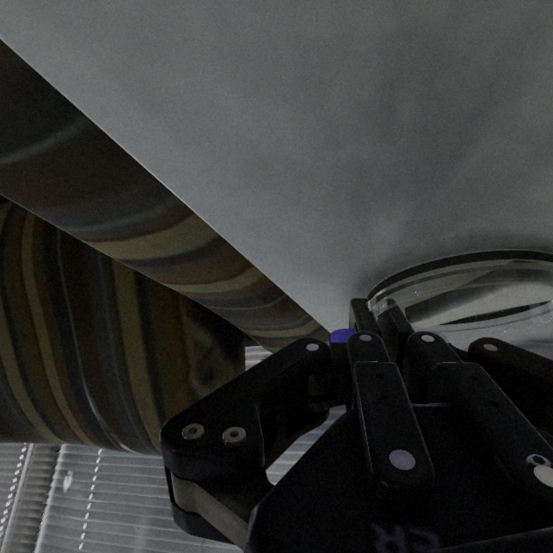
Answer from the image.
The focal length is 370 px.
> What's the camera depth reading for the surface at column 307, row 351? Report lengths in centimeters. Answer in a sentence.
I'd estimate 11.6 cm.
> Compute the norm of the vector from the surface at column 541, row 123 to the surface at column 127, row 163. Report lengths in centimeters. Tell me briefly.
roughly 16.3 cm
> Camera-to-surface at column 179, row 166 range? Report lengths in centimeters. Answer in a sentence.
Its depth is about 9.9 cm.
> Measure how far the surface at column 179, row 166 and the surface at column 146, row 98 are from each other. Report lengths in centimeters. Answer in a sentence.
My estimate is 2.1 cm.
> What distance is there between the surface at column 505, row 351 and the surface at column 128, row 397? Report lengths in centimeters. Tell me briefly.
approx 39.5 cm
